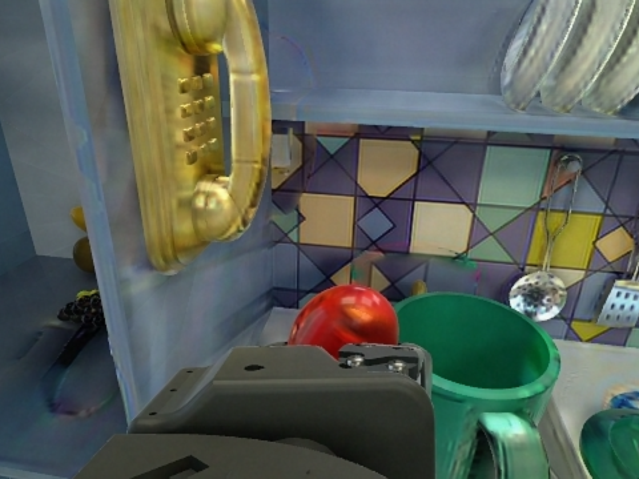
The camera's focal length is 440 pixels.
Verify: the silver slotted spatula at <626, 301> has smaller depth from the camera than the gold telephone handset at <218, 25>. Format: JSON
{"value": false}

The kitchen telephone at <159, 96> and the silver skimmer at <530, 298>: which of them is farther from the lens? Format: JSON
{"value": "silver skimmer"}

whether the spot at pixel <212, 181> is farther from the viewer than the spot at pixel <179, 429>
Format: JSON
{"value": true}

